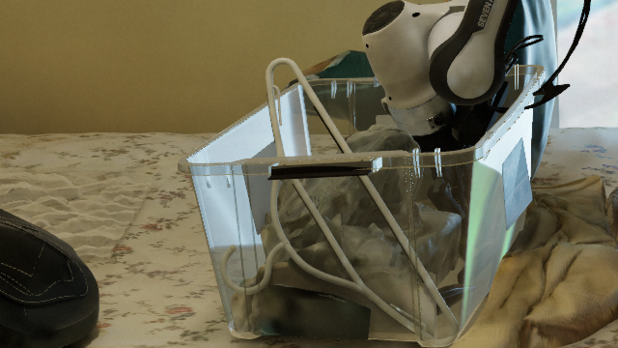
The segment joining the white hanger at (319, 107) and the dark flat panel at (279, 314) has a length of 27 centimeters.
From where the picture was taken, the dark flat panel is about 189 centimeters away.
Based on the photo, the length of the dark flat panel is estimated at 14 centimeters.
